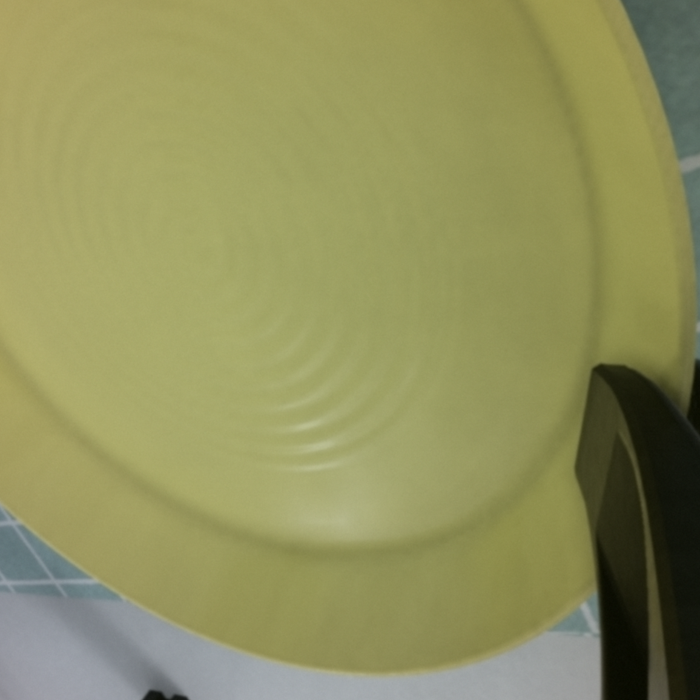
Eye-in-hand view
- closest between point <471, 535> and point <603, 7>: point <603, 7>
- range to point <615, 448> (inches): 4.1
- point <425, 690> vs point <628, 210> farther: point <425, 690>
- distance from camera to point <68, 590> (inches): 16.8
- range to point <687, 236> (inches): 3.7
- direct distance point <68, 590>–point <687, 236> (inches): 16.1
